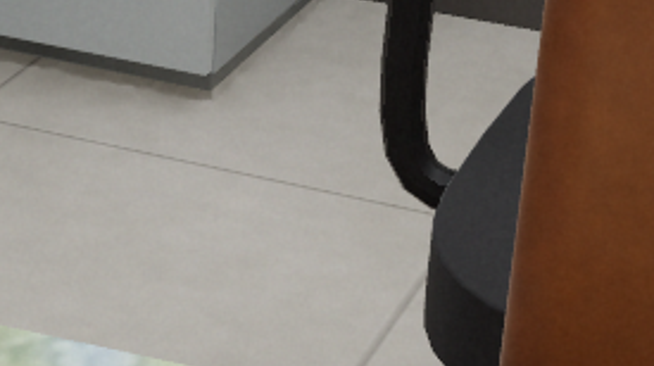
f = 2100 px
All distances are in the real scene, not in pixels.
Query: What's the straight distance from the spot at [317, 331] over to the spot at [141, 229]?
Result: Taking depth into account, the spot at [317, 331] and the spot at [141, 229] are 0.9 ft apart.
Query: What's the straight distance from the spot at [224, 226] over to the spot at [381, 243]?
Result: Taking depth into account, the spot at [224, 226] and the spot at [381, 243] are 0.5 ft apart.
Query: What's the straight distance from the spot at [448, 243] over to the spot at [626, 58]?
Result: Taking depth into account, the spot at [448, 243] and the spot at [626, 58] are 2.2 ft apart.
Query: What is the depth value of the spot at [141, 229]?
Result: The spot at [141, 229] sits 7.1 ft from the camera.
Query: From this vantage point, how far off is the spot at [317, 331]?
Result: The camera's distance to the spot at [317, 331] comes out to 6.5 ft.
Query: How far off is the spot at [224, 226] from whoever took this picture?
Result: The spot at [224, 226] is at a depth of 7.2 ft.
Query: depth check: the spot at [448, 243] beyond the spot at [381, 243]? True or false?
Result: false
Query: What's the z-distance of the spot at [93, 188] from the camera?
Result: The camera is separated from the spot at [93, 188] by 7.4 ft.
